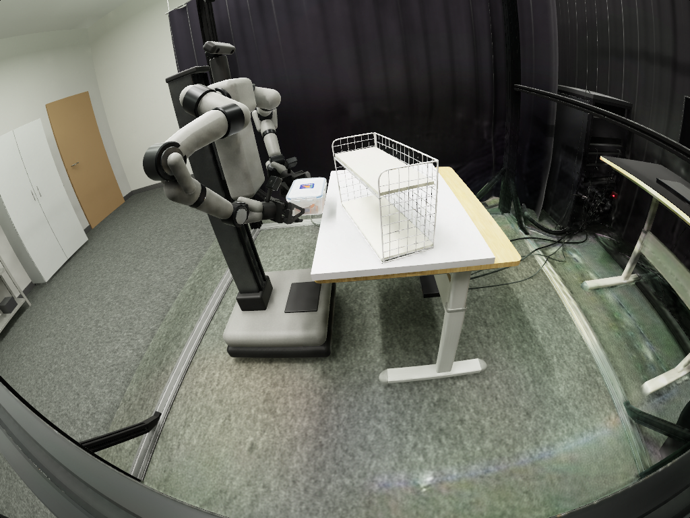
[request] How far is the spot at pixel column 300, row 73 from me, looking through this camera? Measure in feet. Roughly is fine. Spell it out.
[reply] six feet
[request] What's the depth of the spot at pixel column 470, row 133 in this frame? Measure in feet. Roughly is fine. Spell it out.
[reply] seven feet
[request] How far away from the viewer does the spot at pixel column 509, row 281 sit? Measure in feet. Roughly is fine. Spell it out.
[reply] five feet
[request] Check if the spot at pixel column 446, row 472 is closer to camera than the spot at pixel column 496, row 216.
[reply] yes
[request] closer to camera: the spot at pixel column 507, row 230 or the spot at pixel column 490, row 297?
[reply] the spot at pixel column 490, row 297
